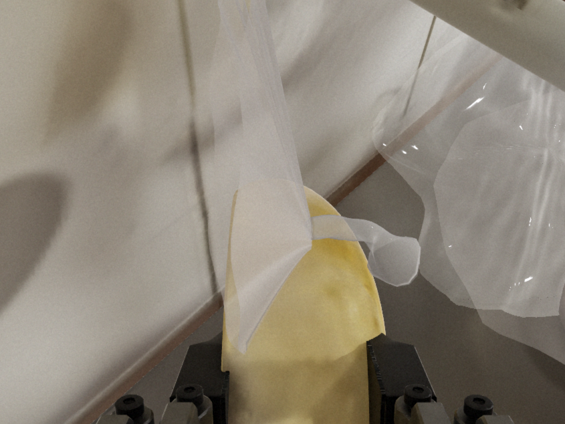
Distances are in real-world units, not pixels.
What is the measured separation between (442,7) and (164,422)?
0.488 ft

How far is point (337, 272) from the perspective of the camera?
0.172m

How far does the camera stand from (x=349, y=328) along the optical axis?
6.44 inches

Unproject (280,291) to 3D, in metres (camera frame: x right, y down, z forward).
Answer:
(-0.001, 0.022, 0.161)

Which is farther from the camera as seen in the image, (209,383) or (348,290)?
(348,290)

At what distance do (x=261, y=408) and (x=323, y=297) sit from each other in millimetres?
36

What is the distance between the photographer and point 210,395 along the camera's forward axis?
5.42 inches

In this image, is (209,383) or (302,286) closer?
(209,383)

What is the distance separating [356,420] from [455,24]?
12.7cm

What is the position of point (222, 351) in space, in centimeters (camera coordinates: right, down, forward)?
(-1.6, 3.7, 15.1)

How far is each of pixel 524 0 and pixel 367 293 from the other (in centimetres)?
10.0

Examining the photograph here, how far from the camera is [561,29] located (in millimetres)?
167

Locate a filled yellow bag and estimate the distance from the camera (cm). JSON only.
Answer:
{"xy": [301, 315], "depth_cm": 15.8}

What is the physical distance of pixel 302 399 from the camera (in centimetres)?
14.8

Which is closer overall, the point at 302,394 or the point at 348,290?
the point at 302,394

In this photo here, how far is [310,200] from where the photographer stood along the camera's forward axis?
19.1 cm

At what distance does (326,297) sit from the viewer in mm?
165

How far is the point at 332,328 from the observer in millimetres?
160
